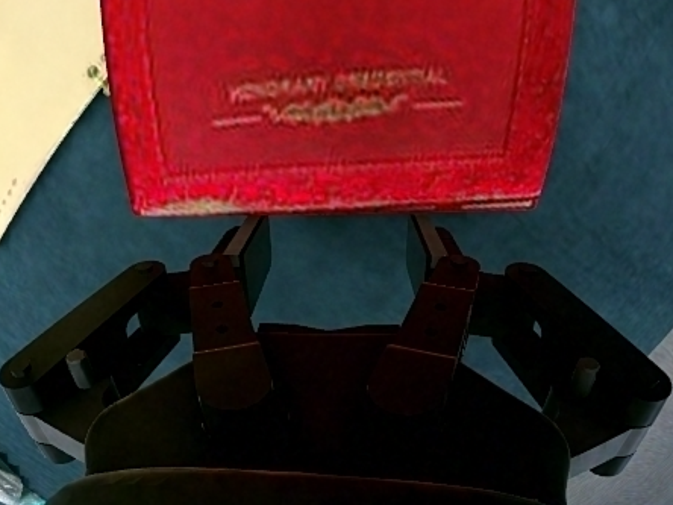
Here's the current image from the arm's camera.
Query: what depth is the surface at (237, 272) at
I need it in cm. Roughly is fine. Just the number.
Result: 12
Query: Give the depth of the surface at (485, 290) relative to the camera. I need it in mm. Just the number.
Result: 107
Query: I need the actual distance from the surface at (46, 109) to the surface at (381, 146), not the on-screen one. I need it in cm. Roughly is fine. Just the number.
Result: 17
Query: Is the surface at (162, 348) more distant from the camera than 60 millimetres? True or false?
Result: True.
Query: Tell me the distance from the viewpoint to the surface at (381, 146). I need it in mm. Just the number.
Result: 132
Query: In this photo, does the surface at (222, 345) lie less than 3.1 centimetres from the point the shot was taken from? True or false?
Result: False.
